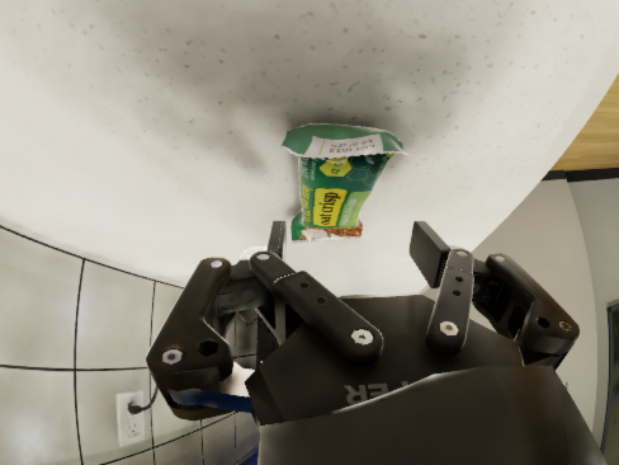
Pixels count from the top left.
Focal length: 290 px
Question: Measure the sideways offset of pixel (445, 221) from the jaws. Report lengths in metres. Digits only. Positive means right.
Answer: 0.114

Question: To get the tool pointing straight at pixel (9, 192), which way do I go and by how much? Report lengths in metres. Digits only. Positive means right and down.
Answer: [-0.304, -0.025]

Question: What is the depth gap between the gripper fingertips and pixel (445, 221), along the approach direction only? Report lengths in metres. Digits only.
Answer: 0.084

Question: Give the along-axis distance from the fingertip plane to pixel (9, 192). Report lengths in metres. Digits only.
Answer: 0.021

Question: What is the projected distance from the fingertips to pixel (345, 269) along the approach direction? Report lengths in metres. Digits only.
Answer: 0.241

